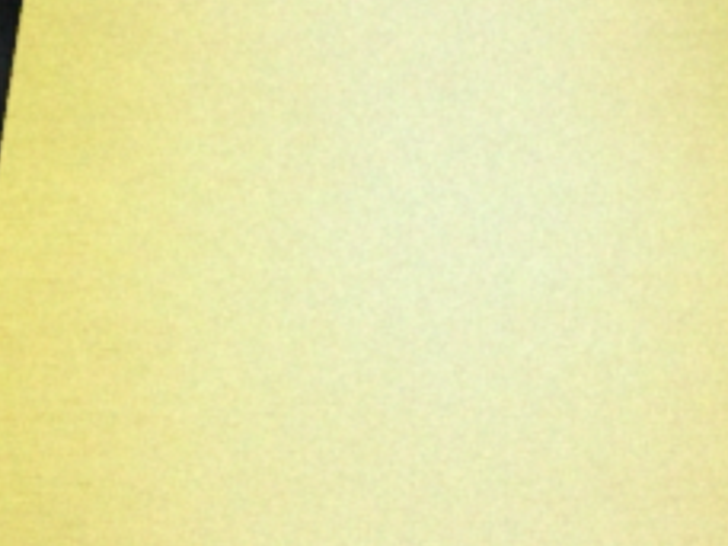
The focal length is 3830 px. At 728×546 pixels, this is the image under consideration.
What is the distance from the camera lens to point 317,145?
1178 mm

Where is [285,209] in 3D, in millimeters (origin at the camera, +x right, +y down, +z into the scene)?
(-24, -19, 1169)

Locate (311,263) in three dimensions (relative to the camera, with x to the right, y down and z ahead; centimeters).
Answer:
(-1.6, -0.3, 115.7)

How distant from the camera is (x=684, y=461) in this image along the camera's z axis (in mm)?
1101

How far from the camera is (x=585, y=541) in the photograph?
109.3cm

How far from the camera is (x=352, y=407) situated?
44.46 inches

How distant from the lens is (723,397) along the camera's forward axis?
1109mm

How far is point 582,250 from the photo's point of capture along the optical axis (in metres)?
1.143

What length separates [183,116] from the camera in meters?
1.192

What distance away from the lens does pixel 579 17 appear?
1186 mm

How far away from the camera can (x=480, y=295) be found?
3.744 feet

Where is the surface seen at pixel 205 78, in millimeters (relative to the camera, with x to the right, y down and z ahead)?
(-49, -61, 1198)
